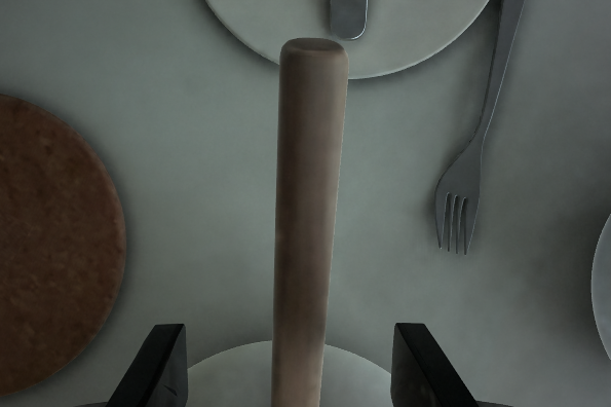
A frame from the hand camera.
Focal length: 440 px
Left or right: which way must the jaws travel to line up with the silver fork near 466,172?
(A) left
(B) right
(B) right
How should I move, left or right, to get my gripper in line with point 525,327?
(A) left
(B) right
(B) right
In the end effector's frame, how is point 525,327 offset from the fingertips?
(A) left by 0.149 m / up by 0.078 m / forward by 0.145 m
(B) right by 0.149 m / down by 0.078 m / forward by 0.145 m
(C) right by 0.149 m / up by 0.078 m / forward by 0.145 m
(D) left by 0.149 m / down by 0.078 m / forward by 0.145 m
(B) right by 0.149 m / down by 0.078 m / forward by 0.145 m
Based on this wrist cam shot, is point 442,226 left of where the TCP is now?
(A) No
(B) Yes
(A) No
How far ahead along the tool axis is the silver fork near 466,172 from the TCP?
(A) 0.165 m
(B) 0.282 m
(A) 0.165 m
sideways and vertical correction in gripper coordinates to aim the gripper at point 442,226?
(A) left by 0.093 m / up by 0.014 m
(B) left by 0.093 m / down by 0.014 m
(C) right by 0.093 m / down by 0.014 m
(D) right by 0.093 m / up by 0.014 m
(C) right by 0.093 m / down by 0.014 m
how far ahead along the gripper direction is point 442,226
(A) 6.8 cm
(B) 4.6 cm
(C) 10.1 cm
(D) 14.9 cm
(D) 14.9 cm
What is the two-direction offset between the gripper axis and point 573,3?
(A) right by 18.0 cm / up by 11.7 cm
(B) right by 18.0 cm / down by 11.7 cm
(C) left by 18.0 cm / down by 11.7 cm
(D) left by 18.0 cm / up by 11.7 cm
(A) right by 18.0 cm / up by 11.7 cm
